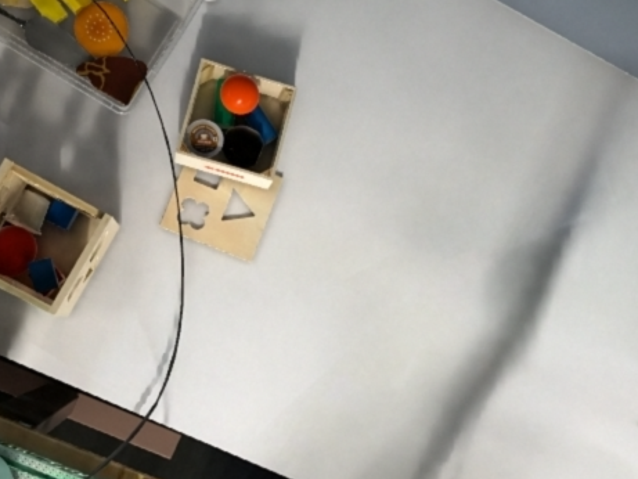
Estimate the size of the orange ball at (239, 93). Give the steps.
True span ≈ 4.9 cm
Endpoints: (239, 75), (239, 113)
Span in the image = 113 − 75 = 38 px
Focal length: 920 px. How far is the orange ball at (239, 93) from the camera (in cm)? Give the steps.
Distance = focal length × true span / span in the image = 920 × 4.9 / 38 = 118.6 cm
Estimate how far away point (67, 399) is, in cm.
204.0
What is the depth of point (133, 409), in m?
1.264
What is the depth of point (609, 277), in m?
1.398
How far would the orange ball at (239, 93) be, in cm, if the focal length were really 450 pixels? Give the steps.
Distance = focal length × true span / span in the image = 450 × 4.9 / 38 = 58.0 cm
